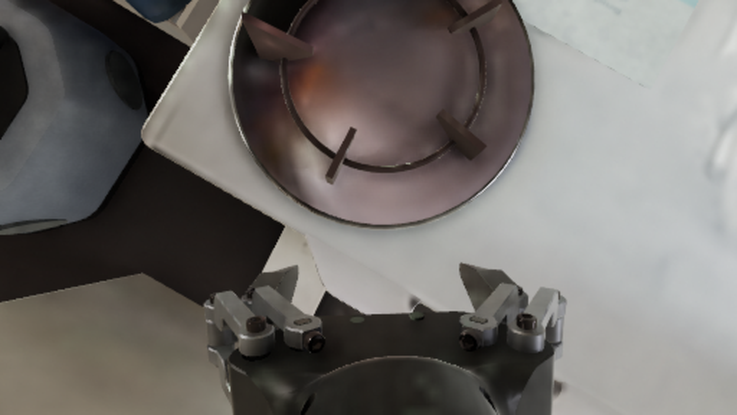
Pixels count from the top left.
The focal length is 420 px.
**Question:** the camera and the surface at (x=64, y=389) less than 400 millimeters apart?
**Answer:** no

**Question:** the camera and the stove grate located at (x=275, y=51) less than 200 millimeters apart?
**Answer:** no

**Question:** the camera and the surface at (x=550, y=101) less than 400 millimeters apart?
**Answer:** yes

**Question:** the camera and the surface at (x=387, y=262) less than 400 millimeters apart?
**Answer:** yes

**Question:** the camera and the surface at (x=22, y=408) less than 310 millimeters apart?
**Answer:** no

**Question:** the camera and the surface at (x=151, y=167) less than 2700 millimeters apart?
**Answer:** yes

